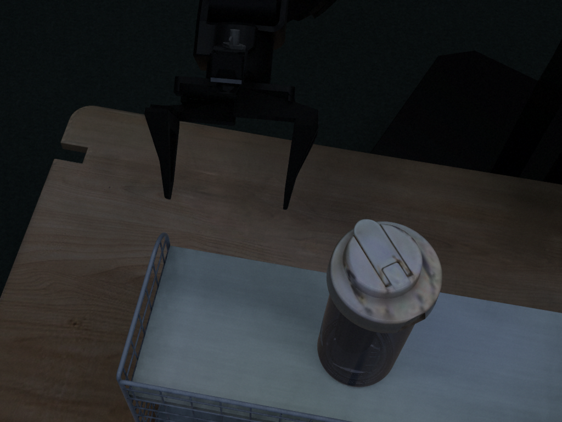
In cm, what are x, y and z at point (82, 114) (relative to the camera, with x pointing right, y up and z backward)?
(-27.8, 13.6, -107.0)

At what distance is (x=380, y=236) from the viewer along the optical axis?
552 mm

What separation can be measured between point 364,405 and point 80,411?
1.180 ft

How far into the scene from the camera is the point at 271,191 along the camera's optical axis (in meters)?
1.02

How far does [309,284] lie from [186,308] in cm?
11.8

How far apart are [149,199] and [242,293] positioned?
330 mm

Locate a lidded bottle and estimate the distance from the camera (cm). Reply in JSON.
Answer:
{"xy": [367, 277], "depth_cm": 53.5}

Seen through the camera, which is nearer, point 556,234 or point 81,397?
point 81,397

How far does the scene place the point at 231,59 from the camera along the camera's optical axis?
56.7cm

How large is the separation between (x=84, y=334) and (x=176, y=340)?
0.26 meters

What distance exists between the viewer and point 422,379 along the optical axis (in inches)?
27.02

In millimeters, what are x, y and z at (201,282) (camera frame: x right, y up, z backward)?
(-76, -68, -725)

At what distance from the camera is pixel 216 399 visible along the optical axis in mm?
619

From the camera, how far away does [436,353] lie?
2.294 ft

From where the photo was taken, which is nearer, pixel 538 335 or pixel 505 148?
pixel 538 335

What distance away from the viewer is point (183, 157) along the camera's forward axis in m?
1.04

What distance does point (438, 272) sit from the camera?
0.55 metres

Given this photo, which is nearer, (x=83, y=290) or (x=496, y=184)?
(x=83, y=290)
